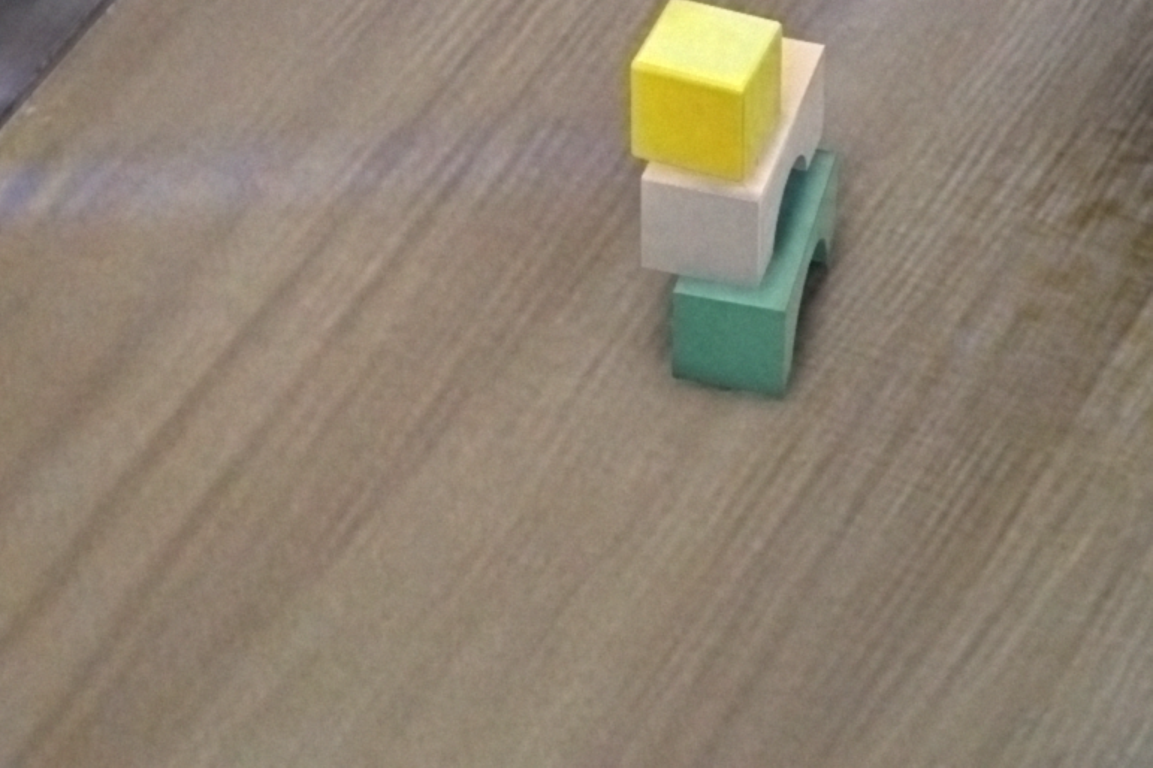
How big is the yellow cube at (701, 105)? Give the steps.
True size ≈ 4.0 cm
Opposite edges: (686, 170), (724, 9)
Apparent size = √((724 - 686)² + (170 - 9)²) = 165 px
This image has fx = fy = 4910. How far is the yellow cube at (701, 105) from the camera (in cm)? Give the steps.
Distance from the camera = focal length · true size / apparent size = 4910 · 4.0 / 165 = 119.0 cm
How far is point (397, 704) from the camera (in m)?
1.154
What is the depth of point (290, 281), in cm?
126.3
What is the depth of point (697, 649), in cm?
116.4
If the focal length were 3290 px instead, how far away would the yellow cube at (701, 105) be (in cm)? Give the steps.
Distance from the camera = focal length · true size / apparent size = 3290 · 4.0 / 165 = 79.8 cm
